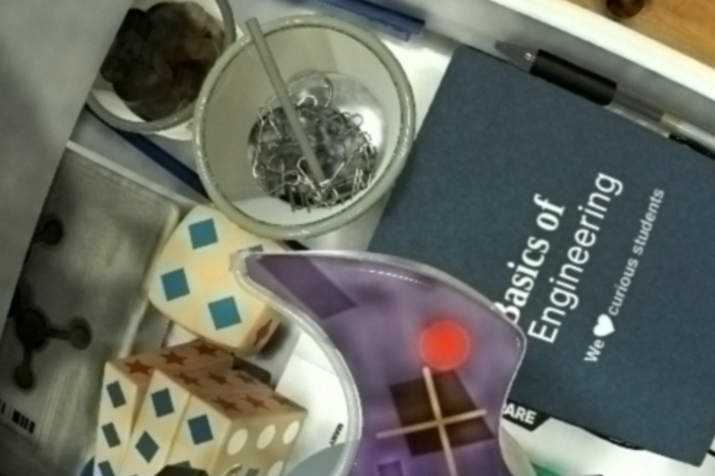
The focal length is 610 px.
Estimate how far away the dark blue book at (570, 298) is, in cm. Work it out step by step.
True size ≈ 12.9 cm
Opposite edges: (523, 406), (647, 127)
Apparent size = √((647 - 523)² + (406 - 127)²) = 305 px
Depth = focal length · true size / apparent size = 610 · 12.9 / 305 = 25.8 cm
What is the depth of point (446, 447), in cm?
6.4
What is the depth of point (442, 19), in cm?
26.9
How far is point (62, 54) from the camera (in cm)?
16.6
